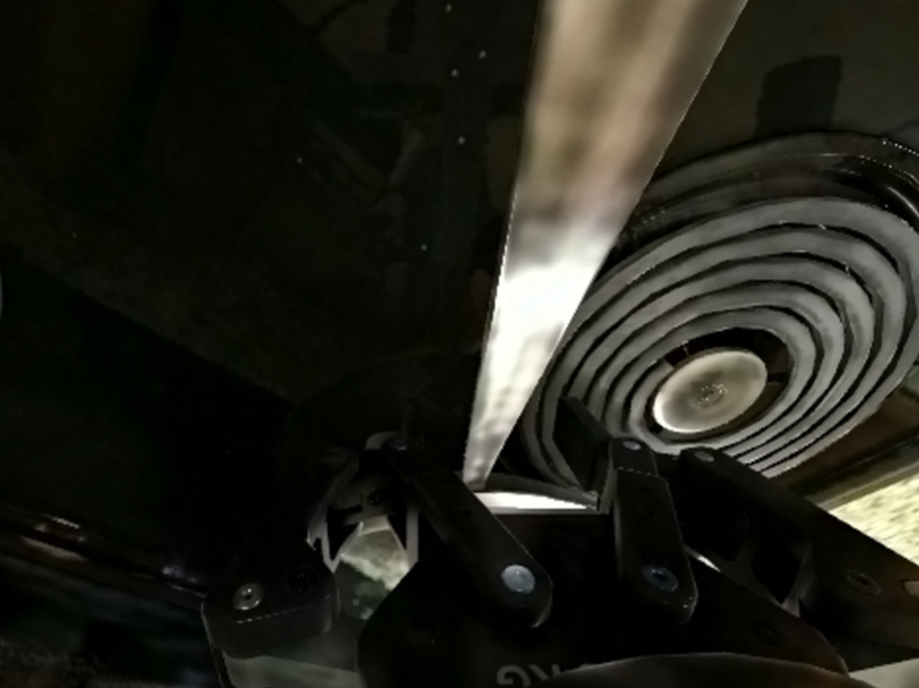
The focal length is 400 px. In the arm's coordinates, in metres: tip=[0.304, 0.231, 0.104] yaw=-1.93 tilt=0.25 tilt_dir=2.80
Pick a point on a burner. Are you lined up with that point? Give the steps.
Burner: at (860, 379)
Where the gripper would land: (472, 353)
Gap right in the picture ≈ 0.197 m
Gap up in the picture ≈ -0.006 m
Picture right, in the arm's axes = (cos(yaw), sin(yaw)) = (cos(-1.93), sin(-1.93)) = (-0.352, -0.936)
Picture up, in the arm's axes = (-sin(yaw), cos(yaw)) = (0.936, -0.352)
Move = gap right × picture right + gap up × picture up = 0.197 × (-0.352, -0.936) + (-0.006) × (0.936, -0.352) = (-0.075, -0.182) m
Goal = tip + move = (0.304, 0.231) + (-0.075, -0.182) = (0.229, 0.049) m
Length of the move = √((-0.075)² + (-0.182)²) = 0.197 m
Lined up (within 0.02 m)? 0.197 ≥ 0.02, so no
